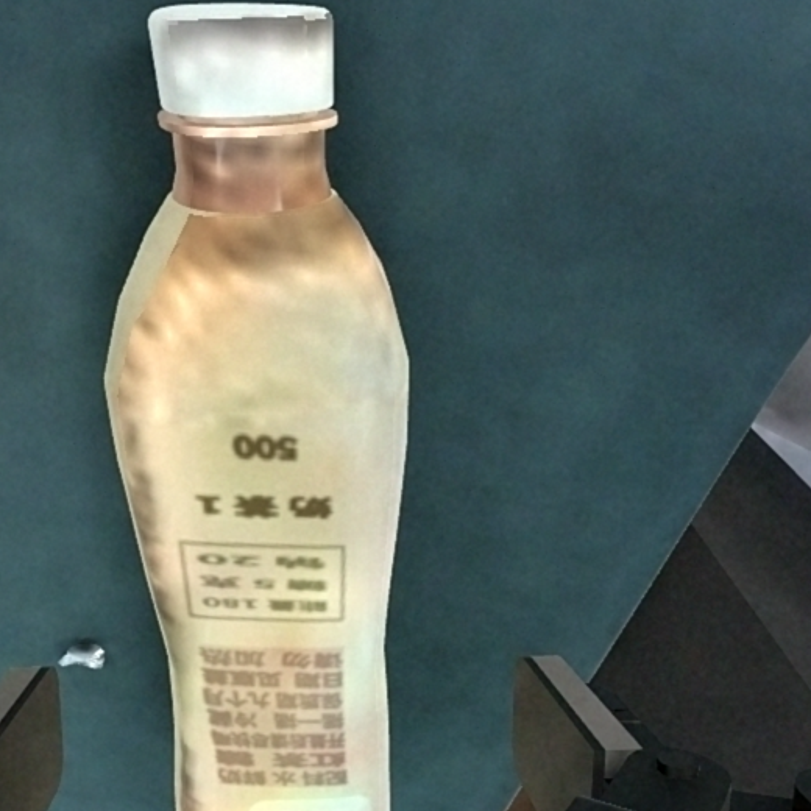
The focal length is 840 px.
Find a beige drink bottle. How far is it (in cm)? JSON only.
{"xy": [258, 248], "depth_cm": 14.1}
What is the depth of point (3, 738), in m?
0.12
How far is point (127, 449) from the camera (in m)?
0.15
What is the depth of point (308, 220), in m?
0.14
